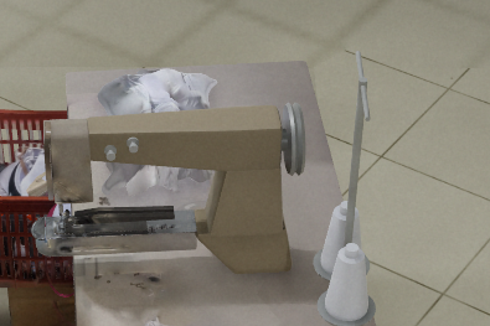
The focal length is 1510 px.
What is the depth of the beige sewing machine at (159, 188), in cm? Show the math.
True size ~ 42.2 cm
Endpoints: (47, 188), (281, 188)
Size in pixels = 281 - 47 = 234 px
Depth = focal length * true size / size in pixels = 1510 * 42.2 / 234 = 272.3 cm
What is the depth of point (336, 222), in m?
2.594
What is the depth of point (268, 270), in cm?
283.3
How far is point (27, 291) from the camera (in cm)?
362.9
